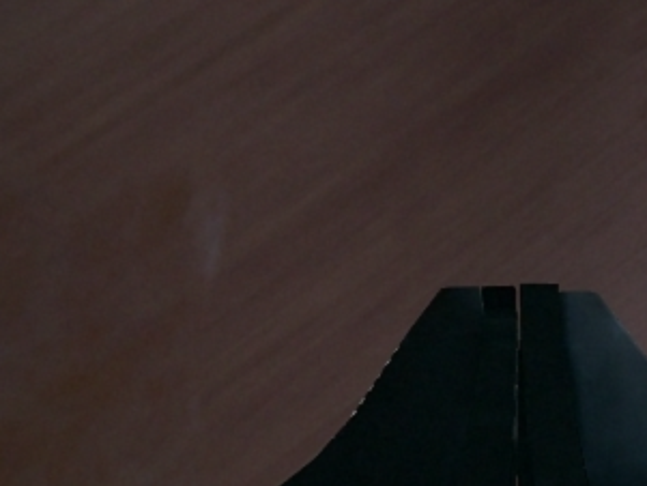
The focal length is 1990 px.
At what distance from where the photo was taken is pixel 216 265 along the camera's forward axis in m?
0.30

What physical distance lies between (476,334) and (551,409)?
1.7cm

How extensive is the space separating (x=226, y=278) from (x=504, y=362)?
194 millimetres

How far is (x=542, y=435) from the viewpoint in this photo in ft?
0.34

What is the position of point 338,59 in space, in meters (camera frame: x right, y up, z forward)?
(0.002, 0.027, 0.297)

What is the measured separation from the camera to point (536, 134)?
1.116 ft

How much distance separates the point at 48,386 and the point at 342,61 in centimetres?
6.4

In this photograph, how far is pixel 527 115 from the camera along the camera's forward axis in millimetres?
336

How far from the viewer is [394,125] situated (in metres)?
0.31

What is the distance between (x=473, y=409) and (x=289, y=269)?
209 millimetres

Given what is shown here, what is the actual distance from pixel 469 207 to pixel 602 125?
1.28 inches

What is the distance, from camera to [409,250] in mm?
333

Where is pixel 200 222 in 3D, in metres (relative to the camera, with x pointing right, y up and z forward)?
(-0.018, 0.003, 0.295)

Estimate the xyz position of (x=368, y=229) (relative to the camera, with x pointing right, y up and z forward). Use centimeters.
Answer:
(0.7, 0.2, 32.2)

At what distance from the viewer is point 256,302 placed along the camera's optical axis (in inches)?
12.32

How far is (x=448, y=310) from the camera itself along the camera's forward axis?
0.13 m

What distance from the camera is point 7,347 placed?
28.2cm
